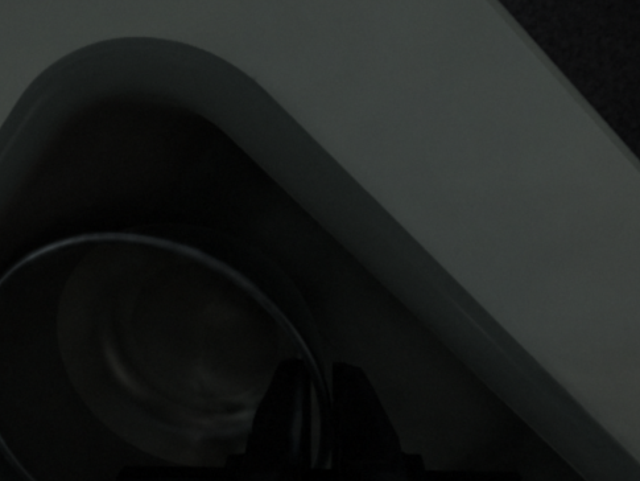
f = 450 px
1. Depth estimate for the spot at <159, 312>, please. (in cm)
About 18.7 centimeters.
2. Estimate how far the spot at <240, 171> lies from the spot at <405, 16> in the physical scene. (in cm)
Just about 9.7 centimeters.
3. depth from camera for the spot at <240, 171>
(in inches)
Roughly 7.1 inches from the viewpoint.
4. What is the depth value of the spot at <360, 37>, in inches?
Depth: 4.0 inches.
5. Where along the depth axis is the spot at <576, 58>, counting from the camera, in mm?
It's 657 millimeters away.
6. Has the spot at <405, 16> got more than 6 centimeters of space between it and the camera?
Yes
